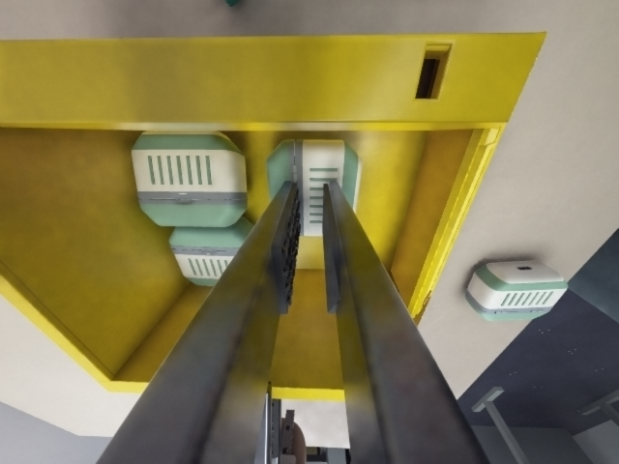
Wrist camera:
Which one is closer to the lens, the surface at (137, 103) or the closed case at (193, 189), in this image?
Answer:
surface at (137, 103)
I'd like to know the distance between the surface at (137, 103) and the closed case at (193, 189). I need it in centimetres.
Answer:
5.8
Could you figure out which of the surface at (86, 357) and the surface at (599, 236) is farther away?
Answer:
surface at (599, 236)
